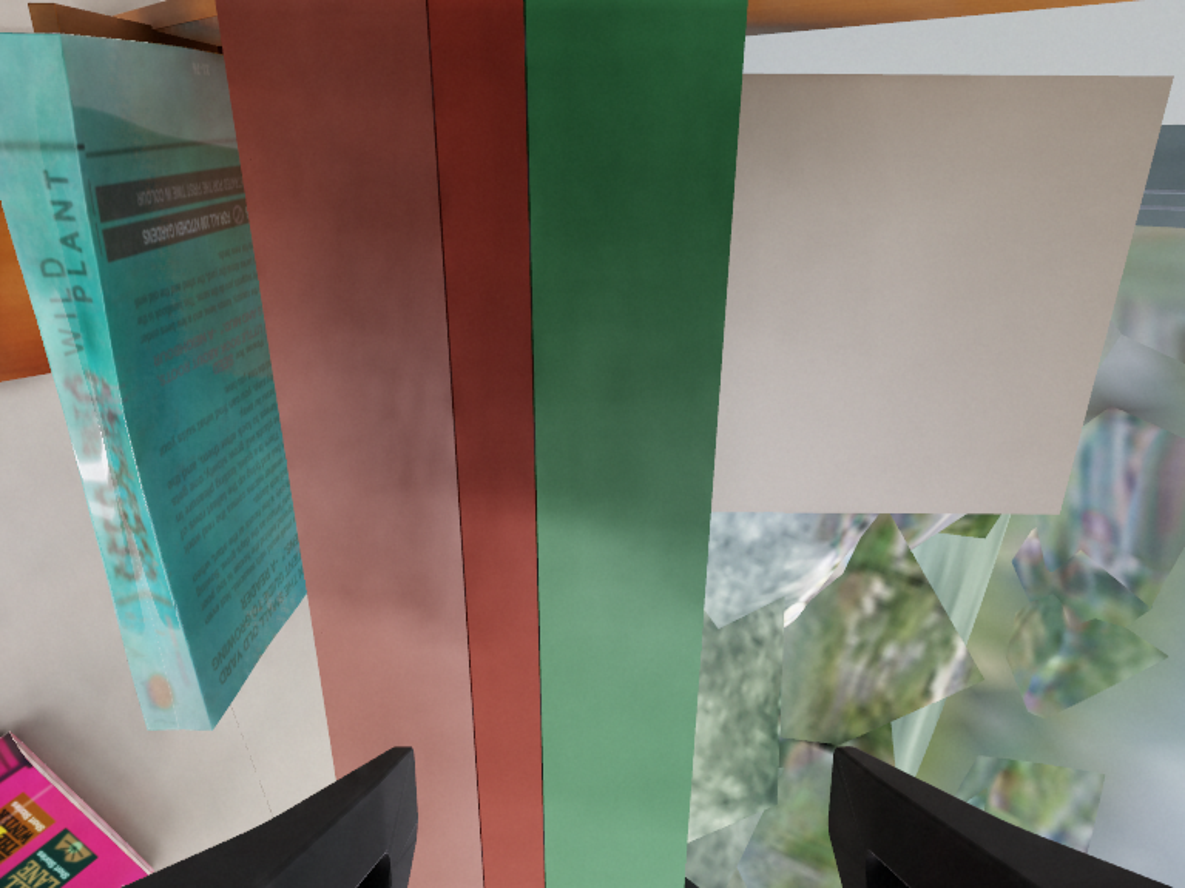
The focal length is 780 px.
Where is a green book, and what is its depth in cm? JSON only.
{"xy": [659, 245], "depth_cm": 10.9}
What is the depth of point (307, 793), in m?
0.643
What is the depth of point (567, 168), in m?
0.106
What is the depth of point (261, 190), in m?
0.107
